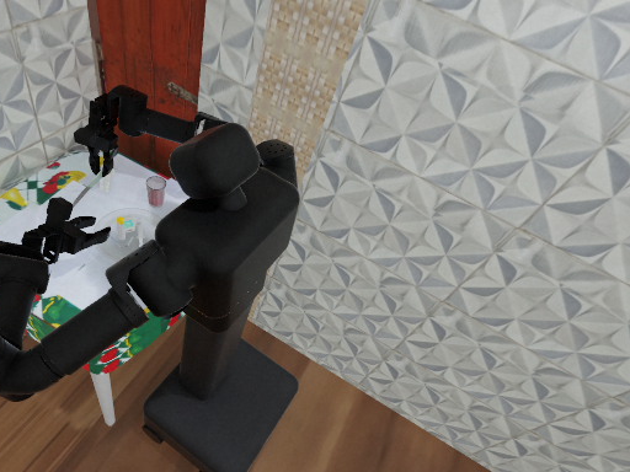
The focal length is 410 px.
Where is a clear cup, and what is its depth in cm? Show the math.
Position in the image: (156, 200)
Edge pixels: (156, 176), (156, 207)
Apparent size = 207 - 176 = 31 px
Physical size ≈ 11.1 cm
Distance = focal length × physical size / apparent size = 410 × 11.1 / 31 = 146.8 cm
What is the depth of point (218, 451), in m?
1.44
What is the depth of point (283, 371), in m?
1.69
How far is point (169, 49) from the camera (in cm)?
129.1
